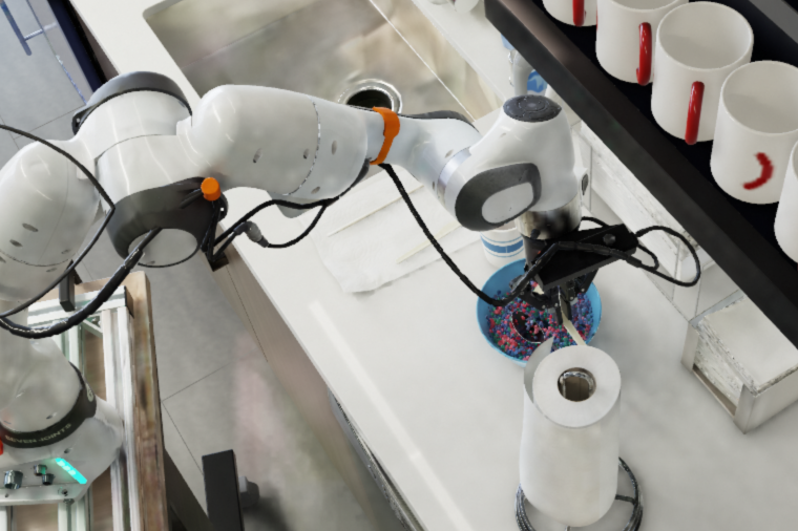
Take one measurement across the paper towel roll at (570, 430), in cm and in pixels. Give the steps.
Physical size ≈ 11.3 cm
Opposite edges: (523, 429), (619, 433)
Apparent size = √((619 − 523)² + (433 − 429)²) = 96 px
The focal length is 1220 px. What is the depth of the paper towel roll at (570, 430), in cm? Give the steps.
Distance from the camera = focal length × physical size / apparent size = 1220 × 11.3 / 96 = 143.6 cm
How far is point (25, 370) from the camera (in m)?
1.421
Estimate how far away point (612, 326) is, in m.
1.760
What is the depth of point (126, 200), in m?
1.209
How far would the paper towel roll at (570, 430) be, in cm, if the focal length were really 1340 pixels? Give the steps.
Distance from the camera = focal length × physical size / apparent size = 1340 × 11.3 / 96 = 157.7 cm
